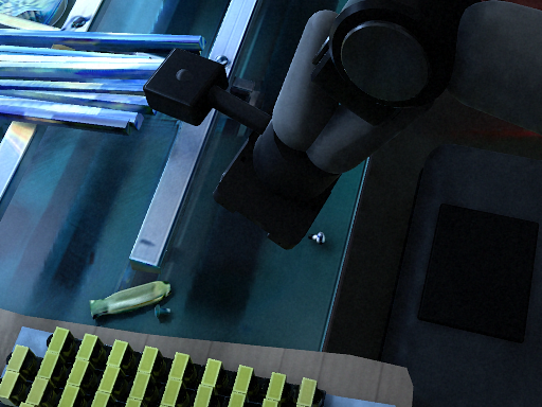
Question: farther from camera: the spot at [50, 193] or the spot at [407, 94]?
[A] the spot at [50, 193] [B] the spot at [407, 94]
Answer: A

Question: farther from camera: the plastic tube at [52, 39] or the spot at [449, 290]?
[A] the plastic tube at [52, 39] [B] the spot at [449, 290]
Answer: B

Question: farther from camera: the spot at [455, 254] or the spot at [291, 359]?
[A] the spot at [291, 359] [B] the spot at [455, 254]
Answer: B

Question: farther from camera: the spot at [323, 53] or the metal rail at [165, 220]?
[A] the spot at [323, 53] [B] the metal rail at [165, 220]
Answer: B

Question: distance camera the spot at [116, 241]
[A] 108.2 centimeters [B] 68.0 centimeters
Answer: B

